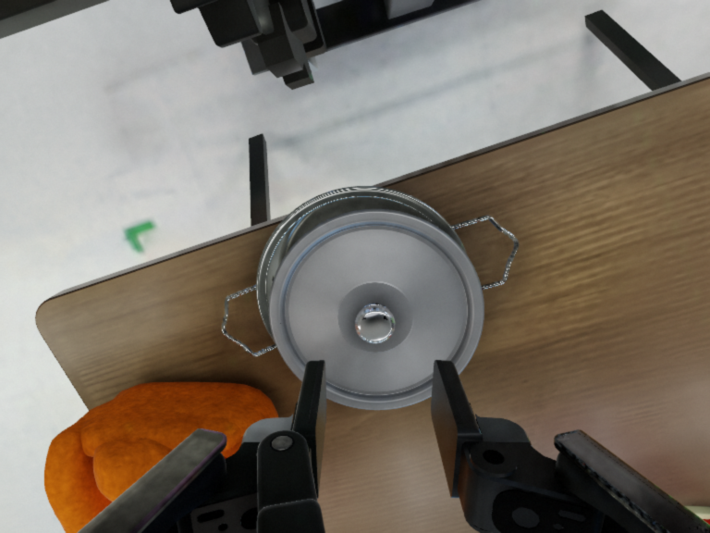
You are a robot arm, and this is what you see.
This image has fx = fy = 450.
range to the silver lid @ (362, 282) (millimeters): 200
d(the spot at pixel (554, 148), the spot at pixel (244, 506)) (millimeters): 197
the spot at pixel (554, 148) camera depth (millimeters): 213
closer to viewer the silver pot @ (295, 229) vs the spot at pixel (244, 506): spot at pixel (244, 506)
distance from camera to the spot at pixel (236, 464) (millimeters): 107
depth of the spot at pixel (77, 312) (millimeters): 248
